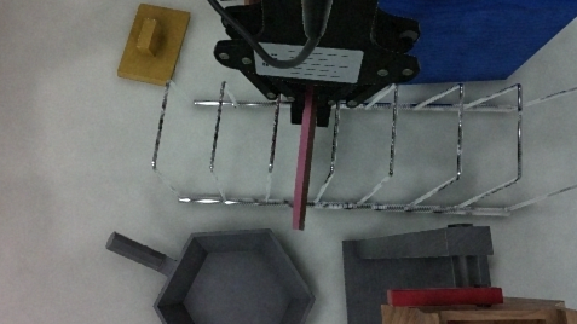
Question: In this picture, how far from the camera is the surface at <217, 30>? Give it in inches. Roughly is fine. Return JSON.
Answer: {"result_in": 16}

Question: How far away from the viewer does the silver wire plate shelf located at <413, 206> sit? Give it in inches. Roughly is fine. Return JSON.
Answer: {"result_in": 15}

Question: How far do you reckon the lid located at <149, 36> is from the pan located at <224, 298>? Give it in inches. Roughly is fine. Return JSON.
Answer: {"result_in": 9}

Question: Has the lid located at <149, 36> got more than 30in of space between it and the camera? Return JSON.
Answer: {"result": false}

Question: Distance of the surface at <223, 207> from camera < 23in? Return JSON.
Answer: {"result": true}

